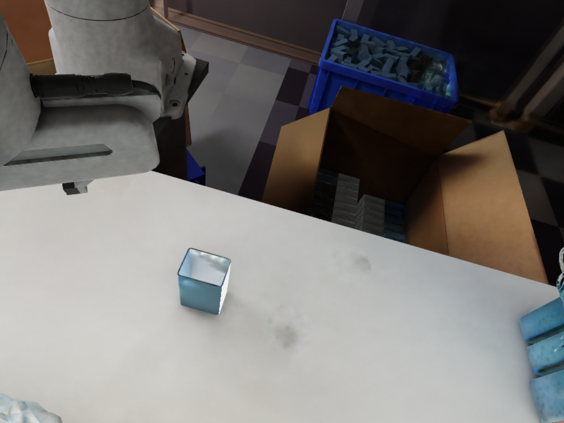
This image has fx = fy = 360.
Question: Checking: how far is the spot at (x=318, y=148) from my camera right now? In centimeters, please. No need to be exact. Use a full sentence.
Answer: From where the picture was taken, the spot at (x=318, y=148) is about 94 centimeters away.

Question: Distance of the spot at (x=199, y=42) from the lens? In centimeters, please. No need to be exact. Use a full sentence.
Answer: From the look of it, the spot at (x=199, y=42) is 187 centimeters from the camera.

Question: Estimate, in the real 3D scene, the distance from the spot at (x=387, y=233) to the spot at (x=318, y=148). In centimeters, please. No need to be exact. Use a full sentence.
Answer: From the spot at (x=387, y=233) to the spot at (x=318, y=148) it is 38 centimeters.

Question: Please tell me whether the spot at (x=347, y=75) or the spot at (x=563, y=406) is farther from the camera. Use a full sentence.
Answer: Out of the spot at (x=347, y=75) and the spot at (x=563, y=406), the one further from the camera is the spot at (x=347, y=75).

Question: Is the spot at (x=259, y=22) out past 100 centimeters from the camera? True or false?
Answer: True

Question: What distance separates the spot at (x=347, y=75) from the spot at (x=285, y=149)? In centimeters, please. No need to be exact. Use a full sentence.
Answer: Taking depth into account, the spot at (x=347, y=75) and the spot at (x=285, y=149) are 65 centimeters apart.

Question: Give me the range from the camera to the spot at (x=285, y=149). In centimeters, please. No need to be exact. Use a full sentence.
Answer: The camera's distance to the spot at (x=285, y=149) comes out to 100 centimeters.

